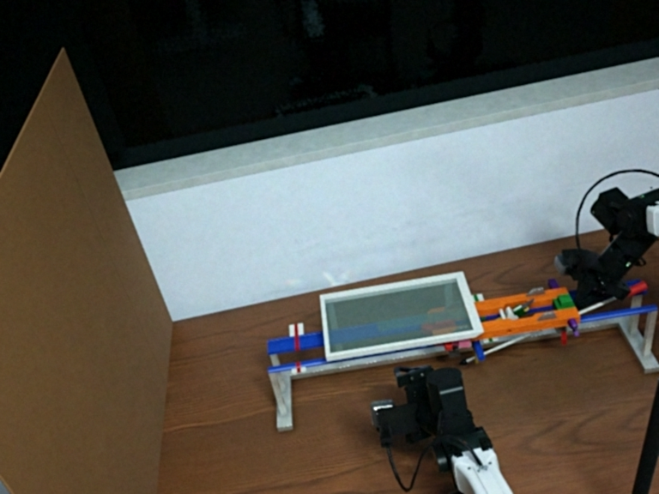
(1) Depth estimate for the orange wooden beam at 504,326, please. Report lengths in m. Digits only.
Solution: 1.37
(2) Please report the distance between the lens and the spot at pixel 284,287. Report lengths in m. Digits only.
Solution: 1.77
(3) Looking at this photo, is the spot at pixel 245,250 or the spot at pixel 129,348 farther from where the picture was taken?
Solution: spot at pixel 245,250
(4) Which is closer to where the photo was taken from, the spot at pixel 455,86 or the framed glass panel at 396,322?
Solution: framed glass panel at 396,322
(5) Depth reading at the spot at pixel 265,408, in m? Digits only.
Solution: 1.52
(6) Along the viewing direction, how far away is the spot at pixel 628,446, in m? Digits only.
Solution: 1.32
(7) how far between the orange wooden beam at 504,326 and the framed glass panel at 396,322
Report lengths in m. Digits only.
Solution: 0.20
